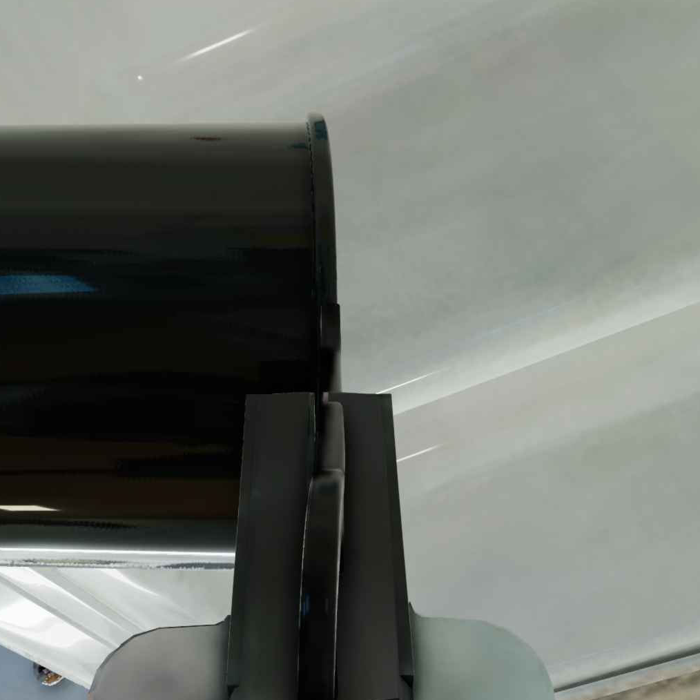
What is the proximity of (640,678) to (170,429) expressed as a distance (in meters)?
0.668

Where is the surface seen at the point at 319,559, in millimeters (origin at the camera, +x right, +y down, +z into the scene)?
(-2, 15, 70)

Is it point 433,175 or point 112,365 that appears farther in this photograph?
point 433,175

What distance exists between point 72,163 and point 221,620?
0.378 meters

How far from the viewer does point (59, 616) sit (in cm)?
43.3

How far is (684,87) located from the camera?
40.5 centimetres

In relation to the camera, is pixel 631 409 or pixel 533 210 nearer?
pixel 533 210

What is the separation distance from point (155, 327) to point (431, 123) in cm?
32.4

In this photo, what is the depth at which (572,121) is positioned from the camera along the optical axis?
0.412 meters

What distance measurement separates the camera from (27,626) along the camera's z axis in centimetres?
42.9

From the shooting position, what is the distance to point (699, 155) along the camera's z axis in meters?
0.390

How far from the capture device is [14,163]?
0.447 feet

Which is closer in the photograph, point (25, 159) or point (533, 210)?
point (25, 159)

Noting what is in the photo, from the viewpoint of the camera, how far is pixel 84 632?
0.452 m

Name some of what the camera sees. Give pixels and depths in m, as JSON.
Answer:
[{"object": "black container", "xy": [70, 289], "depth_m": 0.127}]

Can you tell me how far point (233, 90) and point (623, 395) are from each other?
446mm

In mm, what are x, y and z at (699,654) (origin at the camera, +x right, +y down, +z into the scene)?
(252, 220, 725)

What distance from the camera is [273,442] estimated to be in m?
0.098
